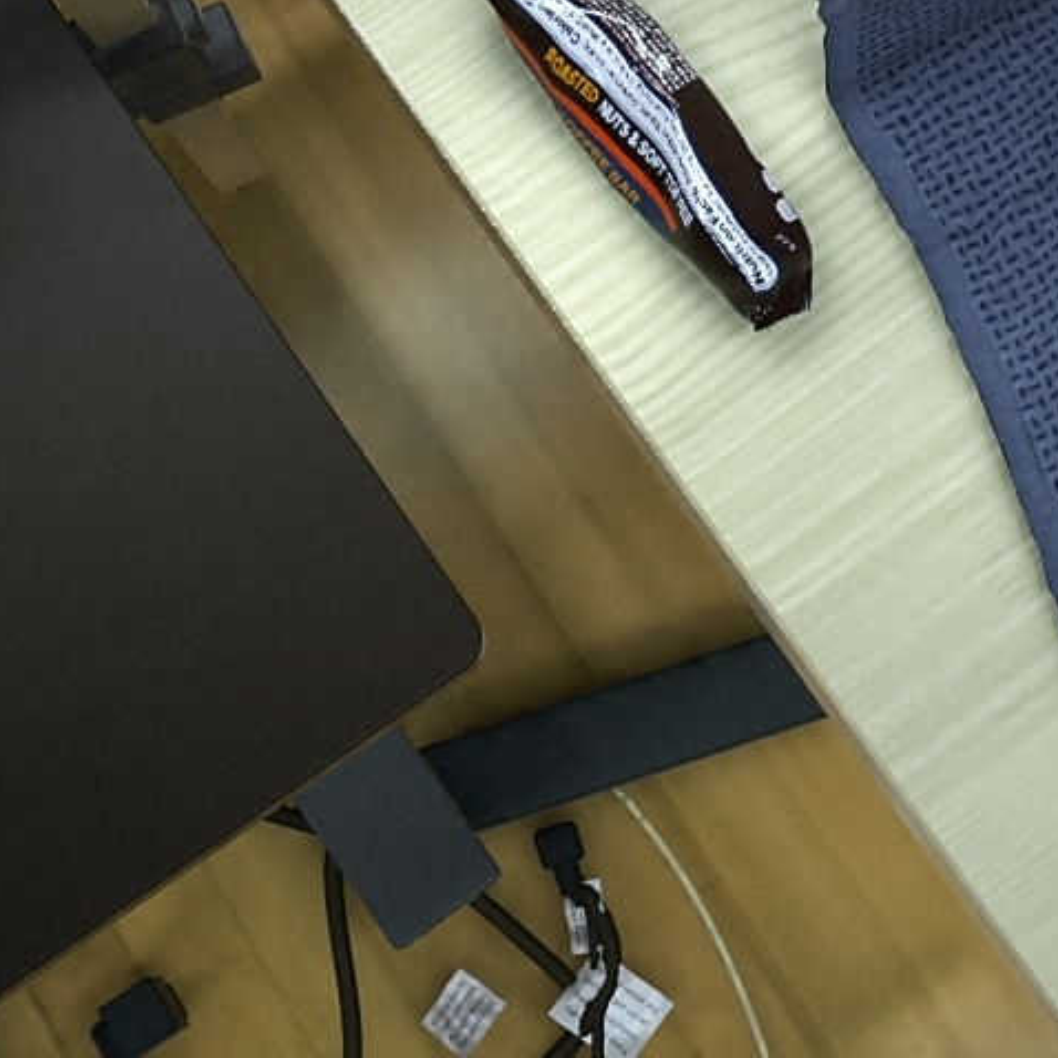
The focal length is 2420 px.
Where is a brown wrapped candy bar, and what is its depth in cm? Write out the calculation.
Location: (587, 54)
Edge pixels: (600, 170), (708, 86)
Apparent size = √((708 − 600)² + (170 − 86)²) = 137 px
True size ≈ 3.9 cm
Depth = focal length × true size / apparent size = 2420 × 3.9 / 137 = 68.9 cm
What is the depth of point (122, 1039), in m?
1.25
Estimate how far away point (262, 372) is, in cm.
55.9
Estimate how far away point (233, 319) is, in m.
0.56
